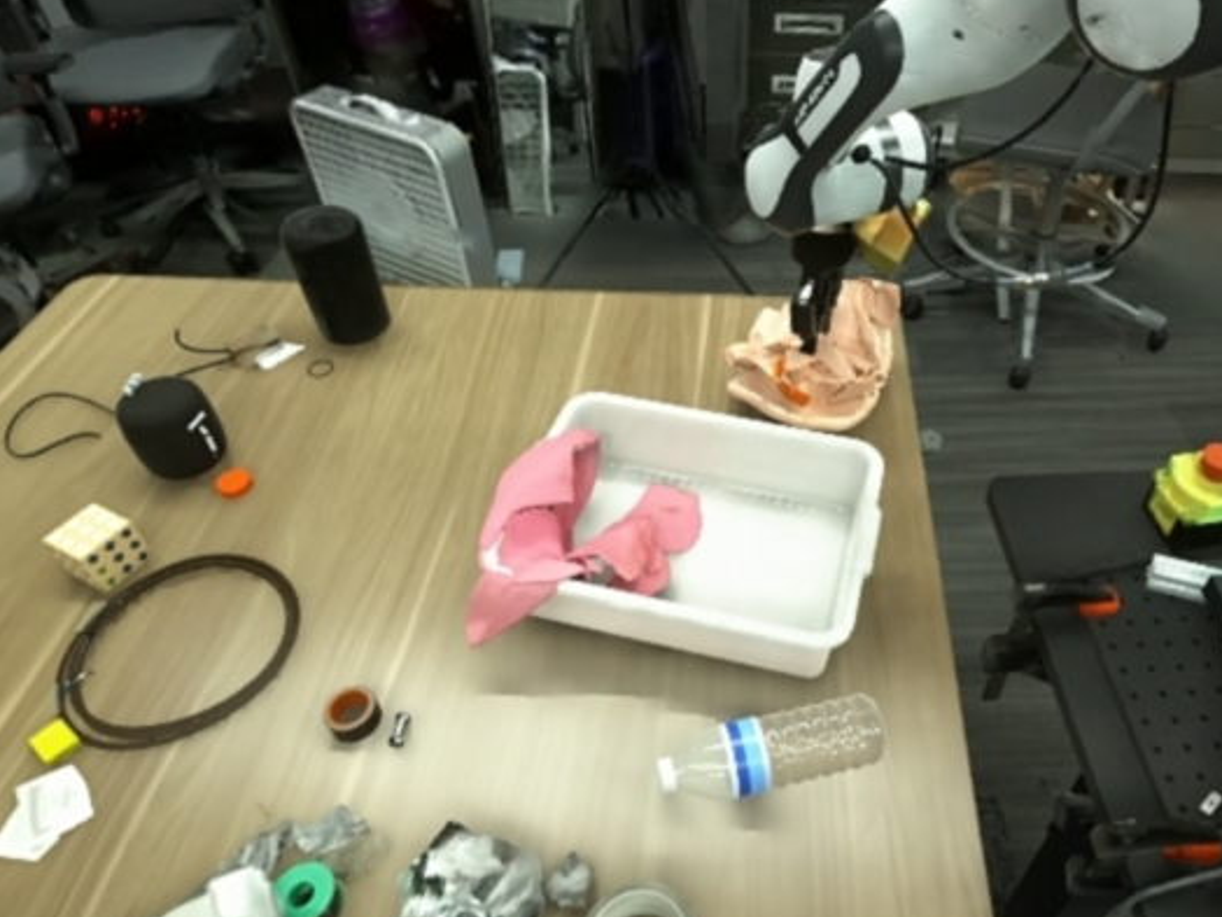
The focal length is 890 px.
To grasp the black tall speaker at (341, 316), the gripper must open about 0.096 metres.
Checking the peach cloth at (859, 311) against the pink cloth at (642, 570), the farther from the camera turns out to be the peach cloth.
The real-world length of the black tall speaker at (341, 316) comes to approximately 0.183 metres.
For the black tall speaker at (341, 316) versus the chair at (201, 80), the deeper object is the chair.
